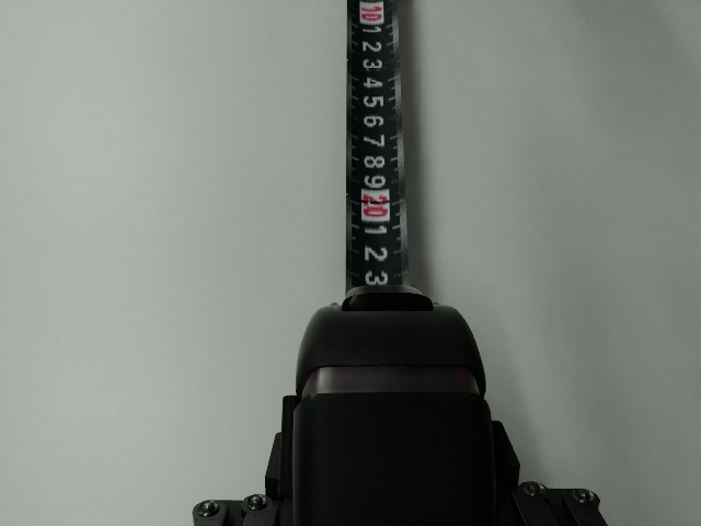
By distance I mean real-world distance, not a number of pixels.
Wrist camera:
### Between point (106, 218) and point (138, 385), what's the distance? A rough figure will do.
3 inches

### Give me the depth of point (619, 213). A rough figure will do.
12 inches

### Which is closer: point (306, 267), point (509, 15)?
point (306, 267)

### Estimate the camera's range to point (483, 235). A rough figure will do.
11 inches

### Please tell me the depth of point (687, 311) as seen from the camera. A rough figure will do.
11 inches

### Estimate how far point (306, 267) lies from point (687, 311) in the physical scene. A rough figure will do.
6 inches

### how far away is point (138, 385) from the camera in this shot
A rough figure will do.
10 inches

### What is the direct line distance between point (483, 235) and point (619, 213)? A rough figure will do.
2 inches

